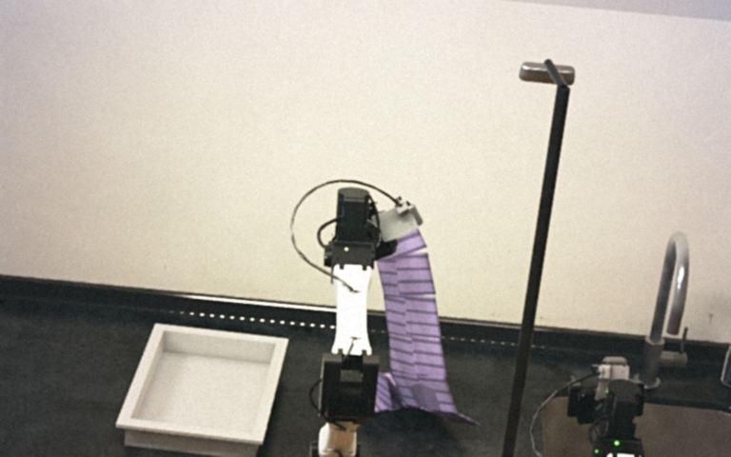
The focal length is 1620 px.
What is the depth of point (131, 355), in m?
3.400
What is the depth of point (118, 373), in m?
3.338
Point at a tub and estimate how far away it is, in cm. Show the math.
Location: (203, 381)
Edges: (132, 383), (273, 400)
Span in pixels = sqrt((273 - 132)^2 + (400 - 383)^2) = 142 px
True span ≈ 28.0 cm
Distance = focal length * true span / span in pixels = 1620 * 28.0 / 142 = 319.4 cm
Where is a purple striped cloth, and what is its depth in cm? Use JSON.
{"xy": [406, 312], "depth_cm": 310.9}
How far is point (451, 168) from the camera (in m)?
3.384
